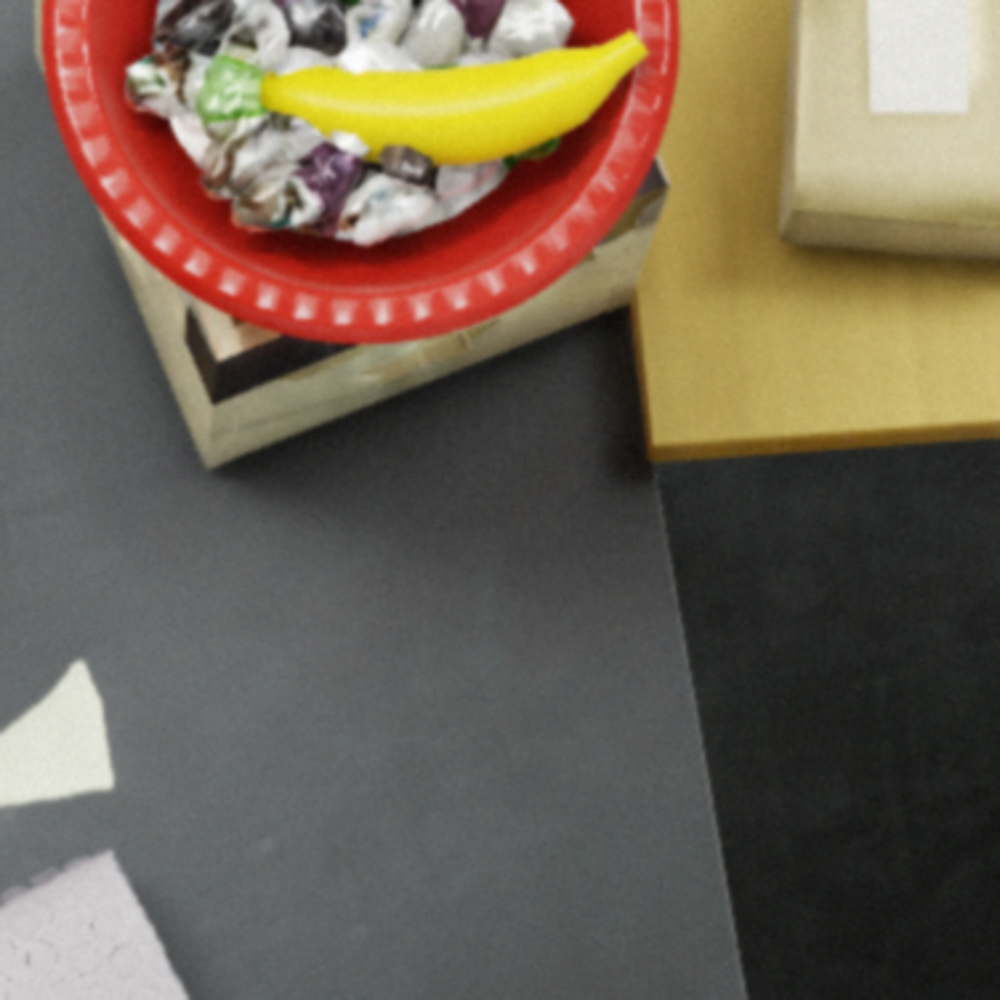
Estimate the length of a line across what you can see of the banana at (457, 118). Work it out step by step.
Real size ≈ 2.6 cm
Endpoints: (452, 69), (463, 164)
Size in pixels = √((463 − 452)² + (164 − 69)²) = 96 px
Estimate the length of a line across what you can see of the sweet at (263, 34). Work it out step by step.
Real size ≈ 2.4 cm
Endpoints: (228, 70), (287, 11)
Size in pixels = √((287 − 228)² + (70 − 11)²) = 83 px
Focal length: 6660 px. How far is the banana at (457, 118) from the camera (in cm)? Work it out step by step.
Distance from the camera = focal length × real size / size in pixels = 6660 × 2.6 / 96 = 180.4 cm
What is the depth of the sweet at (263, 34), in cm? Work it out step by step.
Distance from the camera = focal length × real size / size in pixels = 6660 × 2.4 / 83 = 192.6 cm
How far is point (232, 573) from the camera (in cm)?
198.7
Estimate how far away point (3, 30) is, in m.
2.025
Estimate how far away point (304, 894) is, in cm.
196.4
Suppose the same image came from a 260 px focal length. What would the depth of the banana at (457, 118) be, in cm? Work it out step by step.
Distance from the camera = focal length × real size / size in pixels = 260 × 2.6 / 96 = 7.0 cm
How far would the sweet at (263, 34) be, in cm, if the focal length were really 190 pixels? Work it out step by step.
Distance from the camera = focal length × real size / size in pixels = 190 × 2.4 / 83 = 5.5 cm
